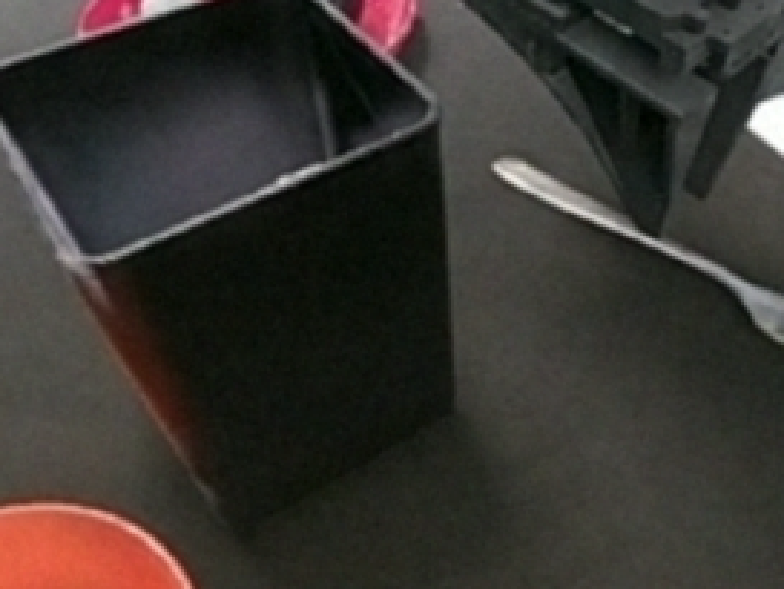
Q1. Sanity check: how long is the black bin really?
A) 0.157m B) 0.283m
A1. A)

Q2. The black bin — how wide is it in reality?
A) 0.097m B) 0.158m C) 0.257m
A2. A)

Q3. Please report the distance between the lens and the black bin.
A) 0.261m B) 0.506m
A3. A)

